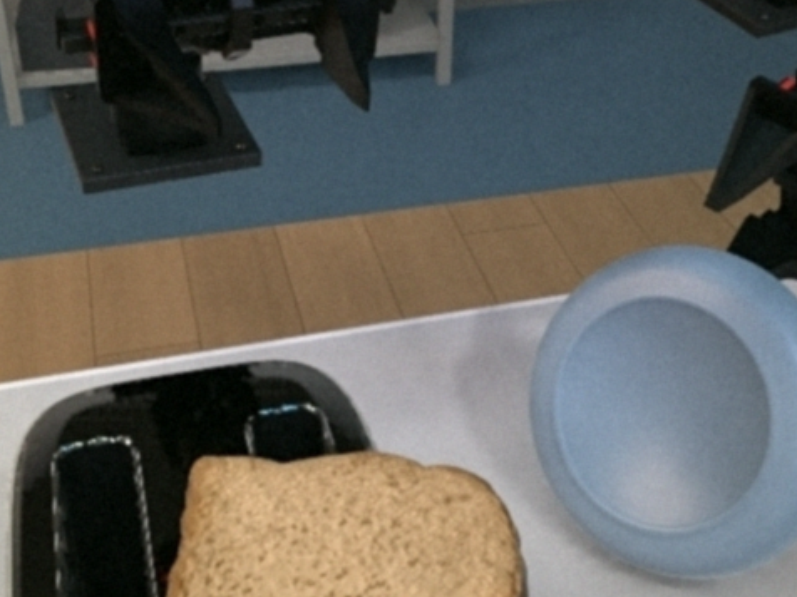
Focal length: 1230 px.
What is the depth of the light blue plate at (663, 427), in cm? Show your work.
Actual size ≈ 20.2 cm
Edge pixels: (688, 245), (688, 578)
Apparent size = 578 - 245 = 333 px
Depth = focal length * actual size / apparent size = 1230 * 20.2 / 333 = 74.6 cm
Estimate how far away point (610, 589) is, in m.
0.774
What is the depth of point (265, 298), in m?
2.253
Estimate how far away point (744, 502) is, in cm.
71.8
